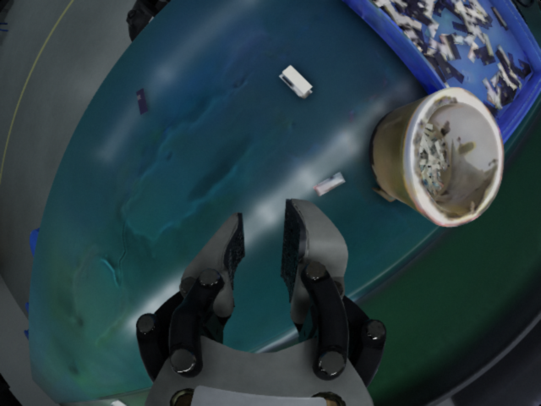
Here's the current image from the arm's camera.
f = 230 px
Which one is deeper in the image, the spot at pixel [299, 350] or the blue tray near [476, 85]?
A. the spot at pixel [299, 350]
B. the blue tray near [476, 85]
B.
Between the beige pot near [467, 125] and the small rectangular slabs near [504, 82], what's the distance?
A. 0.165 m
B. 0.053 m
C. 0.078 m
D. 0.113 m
A.
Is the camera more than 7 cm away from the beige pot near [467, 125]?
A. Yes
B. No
A.
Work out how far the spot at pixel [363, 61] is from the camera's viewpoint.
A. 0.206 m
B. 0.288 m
A.
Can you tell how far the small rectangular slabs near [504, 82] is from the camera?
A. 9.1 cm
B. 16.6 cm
B.
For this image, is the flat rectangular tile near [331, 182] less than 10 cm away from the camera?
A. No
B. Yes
A.
